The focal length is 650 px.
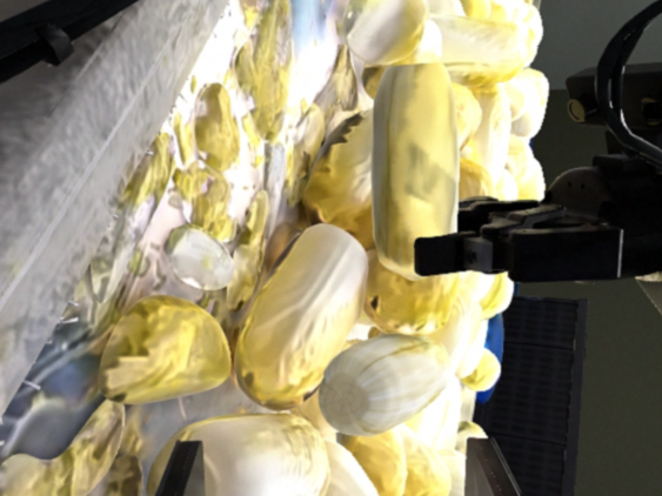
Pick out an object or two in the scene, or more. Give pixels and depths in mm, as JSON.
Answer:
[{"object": "pale yellow rounded cylinder", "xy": [416, 114], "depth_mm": 340}]

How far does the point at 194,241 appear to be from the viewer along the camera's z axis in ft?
1.208

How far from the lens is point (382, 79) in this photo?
35.3 centimetres

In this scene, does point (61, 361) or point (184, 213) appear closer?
point (61, 361)

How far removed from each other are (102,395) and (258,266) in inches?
5.84

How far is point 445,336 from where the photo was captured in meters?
0.581

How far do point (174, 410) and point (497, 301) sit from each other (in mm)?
496

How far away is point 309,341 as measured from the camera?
0.415 metres

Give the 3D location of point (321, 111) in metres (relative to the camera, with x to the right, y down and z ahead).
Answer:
(-0.008, -0.112, 0.526)

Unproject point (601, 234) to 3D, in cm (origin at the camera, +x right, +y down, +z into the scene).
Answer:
(14.2, -0.7, 34.1)

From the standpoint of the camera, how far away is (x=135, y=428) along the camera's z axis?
0.340m

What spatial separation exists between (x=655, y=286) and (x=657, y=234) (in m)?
0.059

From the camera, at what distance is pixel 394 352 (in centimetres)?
43.1

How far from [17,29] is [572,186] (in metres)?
0.376

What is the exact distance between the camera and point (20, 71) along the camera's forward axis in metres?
0.101

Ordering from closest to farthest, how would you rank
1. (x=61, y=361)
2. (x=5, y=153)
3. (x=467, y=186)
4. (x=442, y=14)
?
(x=5, y=153), (x=61, y=361), (x=467, y=186), (x=442, y=14)

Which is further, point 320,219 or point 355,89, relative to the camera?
point 355,89

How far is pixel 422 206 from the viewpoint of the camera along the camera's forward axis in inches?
13.75
